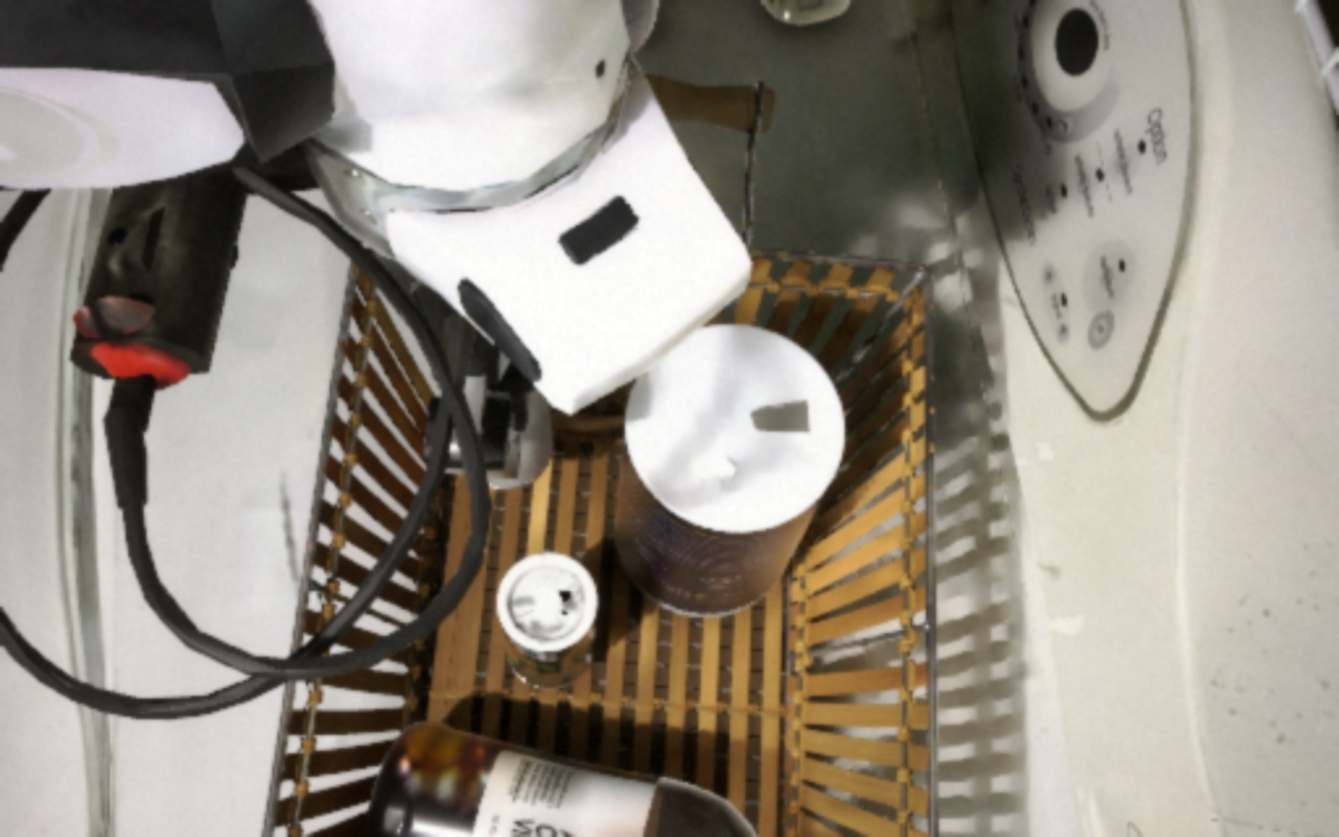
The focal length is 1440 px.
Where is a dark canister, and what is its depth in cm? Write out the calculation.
Position in the image: (686, 485)
Opposite edges: (620, 460), (831, 482)
Size in pixels = sqrt((831 - 620)**2 + (482 - 460)**2) = 212 px
Physical size ~ 8.3 cm
Distance from the camera = focal length * physical size / size in pixels = 1440 * 8.3 / 212 = 56.4 cm
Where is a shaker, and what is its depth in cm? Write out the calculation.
Position in the image: (537, 589)
Opposite edges: (502, 630), (595, 611)
Size in pixels = sqrt((595 - 502)**2 + (630 - 611)**2) = 95 px
Physical size ~ 3.8 cm
Distance from the camera = focal length * physical size / size in pixels = 1440 * 3.8 / 95 = 57.6 cm
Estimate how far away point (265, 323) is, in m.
0.711
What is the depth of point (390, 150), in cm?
33.3
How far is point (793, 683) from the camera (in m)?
0.654
